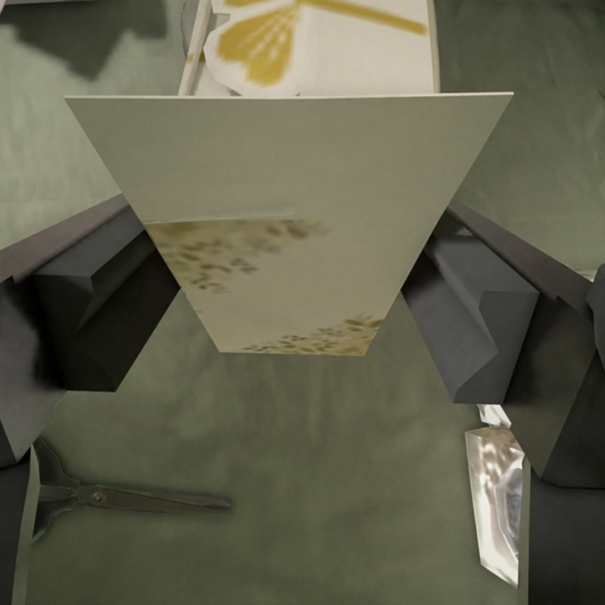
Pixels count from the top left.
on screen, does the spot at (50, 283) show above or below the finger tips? Below.
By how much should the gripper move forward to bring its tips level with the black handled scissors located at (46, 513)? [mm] 36 millimetres.
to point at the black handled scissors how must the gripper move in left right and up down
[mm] Left by 142 millimetres, down by 179 millimetres.
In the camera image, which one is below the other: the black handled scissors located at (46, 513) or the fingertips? The black handled scissors located at (46, 513).
